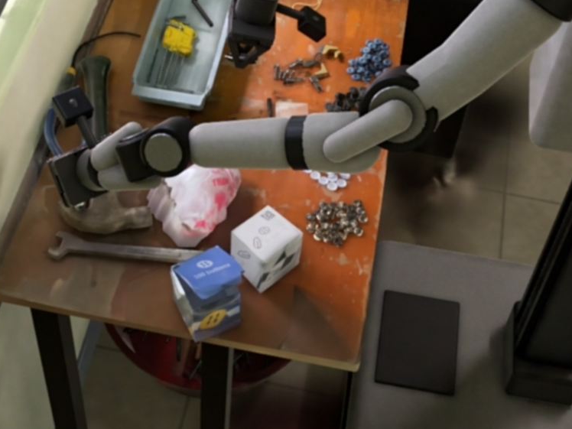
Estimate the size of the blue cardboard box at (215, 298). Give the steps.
Physical size ≈ 10.6 cm
Opposite edges: (195, 255), (229, 328)
Size in the image = sqrt((229 - 195)^2 + (328 - 255)^2) = 81 px
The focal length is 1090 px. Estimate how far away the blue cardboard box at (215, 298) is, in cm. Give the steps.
Depth = focal length * physical size / size in the image = 1090 * 10.6 / 81 = 142.6 cm
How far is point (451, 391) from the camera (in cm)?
200.3
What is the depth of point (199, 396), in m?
2.17
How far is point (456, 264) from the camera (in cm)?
220.1
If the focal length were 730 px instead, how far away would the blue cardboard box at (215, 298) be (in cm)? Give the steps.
Depth = focal length * physical size / size in the image = 730 * 10.6 / 81 = 95.5 cm
